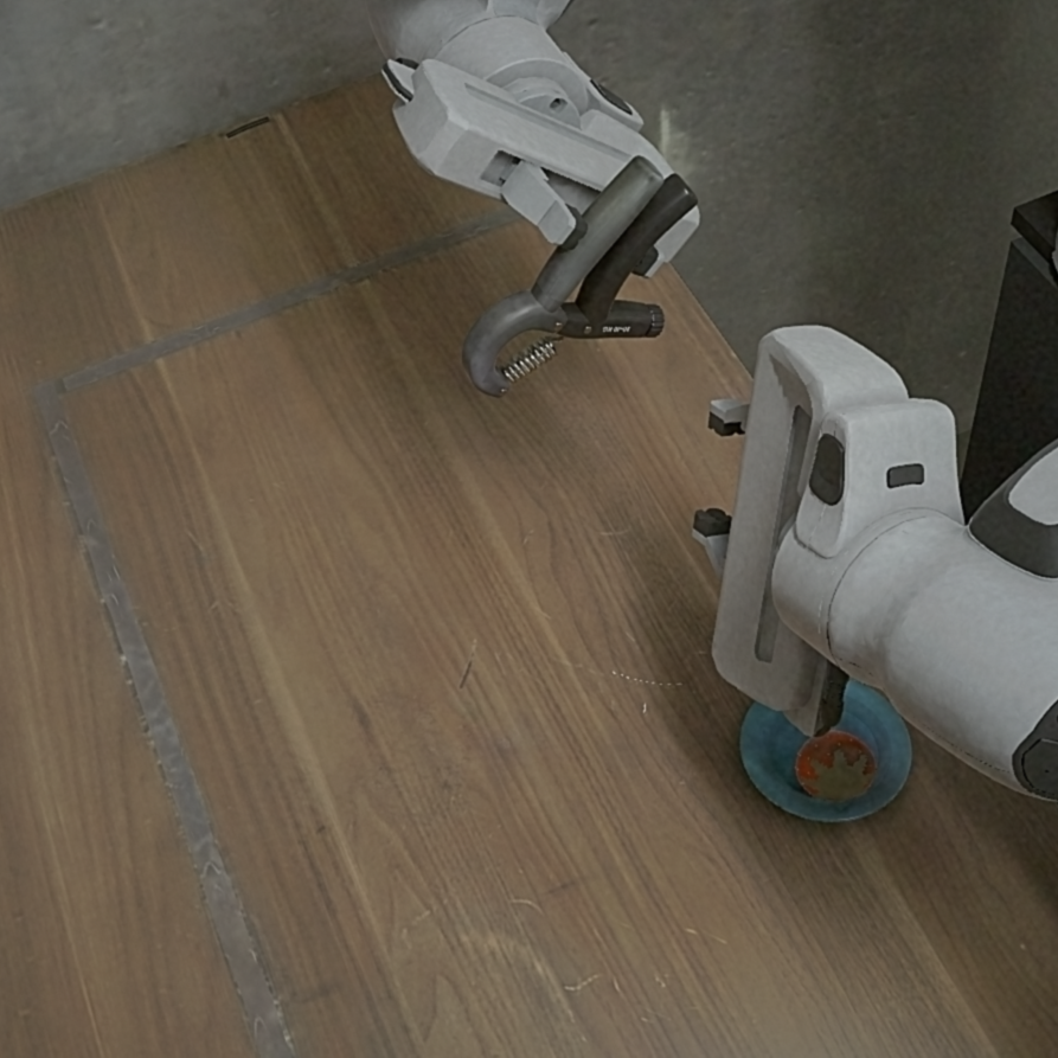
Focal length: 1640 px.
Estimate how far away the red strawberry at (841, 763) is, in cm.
94.6
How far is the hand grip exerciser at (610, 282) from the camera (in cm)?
89.9
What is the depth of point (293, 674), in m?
1.085
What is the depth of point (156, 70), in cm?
137.9
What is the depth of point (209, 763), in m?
1.055
